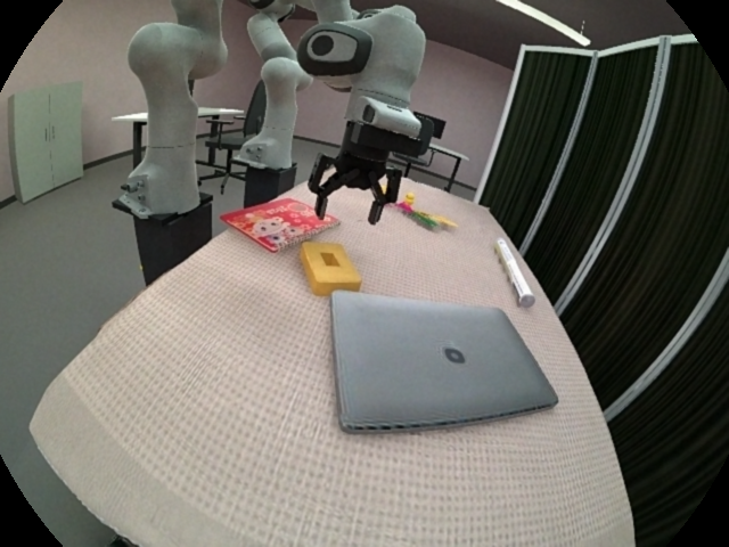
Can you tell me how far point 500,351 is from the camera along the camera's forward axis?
0.371m

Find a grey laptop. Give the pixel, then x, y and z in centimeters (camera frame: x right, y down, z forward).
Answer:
(402, 384), at (4.2, 12.1, 28.8)

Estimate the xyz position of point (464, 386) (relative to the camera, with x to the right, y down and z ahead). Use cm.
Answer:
(11.9, 13.5, 30.2)

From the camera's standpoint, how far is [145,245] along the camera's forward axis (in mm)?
506

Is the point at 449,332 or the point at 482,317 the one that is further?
the point at 482,317

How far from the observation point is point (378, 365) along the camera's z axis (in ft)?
0.998

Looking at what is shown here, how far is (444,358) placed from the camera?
0.336 m

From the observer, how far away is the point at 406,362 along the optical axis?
1.038 ft

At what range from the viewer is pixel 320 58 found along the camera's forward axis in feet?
0.958

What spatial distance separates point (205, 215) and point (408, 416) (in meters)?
0.590

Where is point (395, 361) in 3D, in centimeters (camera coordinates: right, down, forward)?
(3.6, 10.3, 31.4)

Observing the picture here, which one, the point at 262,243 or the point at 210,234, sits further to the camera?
the point at 210,234

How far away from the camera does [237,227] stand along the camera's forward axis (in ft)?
1.636

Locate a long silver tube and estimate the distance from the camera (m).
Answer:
[525, 293], 0.520 m

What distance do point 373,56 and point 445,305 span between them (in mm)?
387

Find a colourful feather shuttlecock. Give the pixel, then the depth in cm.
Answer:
[422, 218], 77.5 cm

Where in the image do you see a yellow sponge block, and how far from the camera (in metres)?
[336, 269], 0.423 metres

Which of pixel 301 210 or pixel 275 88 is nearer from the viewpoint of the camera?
pixel 301 210

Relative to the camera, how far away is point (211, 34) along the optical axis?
0.344 metres

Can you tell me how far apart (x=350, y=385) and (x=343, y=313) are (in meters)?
0.111

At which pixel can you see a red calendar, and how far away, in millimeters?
[288, 223], 555 millimeters

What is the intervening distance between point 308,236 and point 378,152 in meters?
0.228
